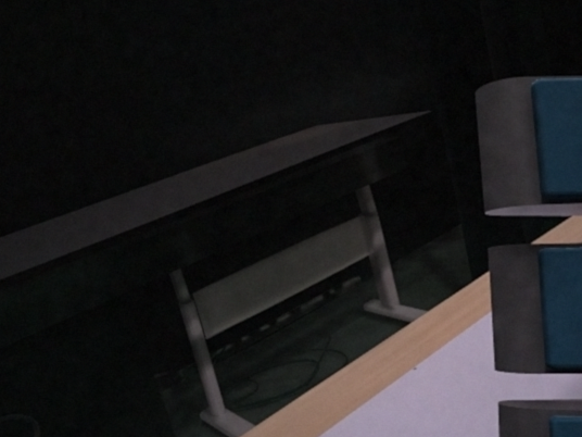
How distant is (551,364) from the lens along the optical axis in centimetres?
11.2

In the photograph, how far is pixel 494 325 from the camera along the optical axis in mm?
122

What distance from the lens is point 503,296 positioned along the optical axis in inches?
4.70

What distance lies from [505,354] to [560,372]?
1.0 centimetres

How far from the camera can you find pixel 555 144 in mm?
110

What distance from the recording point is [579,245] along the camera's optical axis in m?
0.116

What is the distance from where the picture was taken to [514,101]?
114 millimetres

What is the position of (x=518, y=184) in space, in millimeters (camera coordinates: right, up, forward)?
(42, 6, 113)

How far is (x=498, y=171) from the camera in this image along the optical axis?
0.115 meters

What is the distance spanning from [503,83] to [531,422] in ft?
0.208

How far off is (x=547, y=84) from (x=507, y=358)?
5.2 centimetres

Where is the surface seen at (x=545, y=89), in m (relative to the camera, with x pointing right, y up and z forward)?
(0.047, 0.023, 0.112)

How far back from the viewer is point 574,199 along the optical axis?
112 mm

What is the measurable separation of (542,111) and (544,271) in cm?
2.9

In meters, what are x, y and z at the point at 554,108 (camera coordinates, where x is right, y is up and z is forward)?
(0.048, 0.020, 0.111)

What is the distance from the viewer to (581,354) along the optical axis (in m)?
0.111
